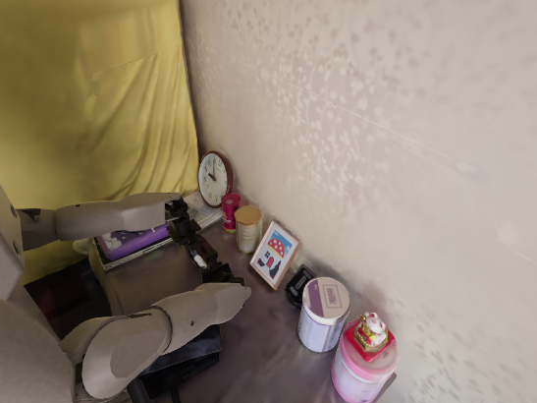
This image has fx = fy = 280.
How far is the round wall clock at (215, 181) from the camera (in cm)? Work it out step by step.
Real size ≈ 25.9 cm
Edge pixels: (215, 150), (215, 209)
Size in pixels = 209 - 150 = 59 px
Depth = focal length × real size / size in pixels = 280 × 25.9 / 59 = 122.9 cm
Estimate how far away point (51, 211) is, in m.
0.765
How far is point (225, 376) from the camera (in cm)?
75.9
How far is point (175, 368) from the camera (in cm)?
74.9
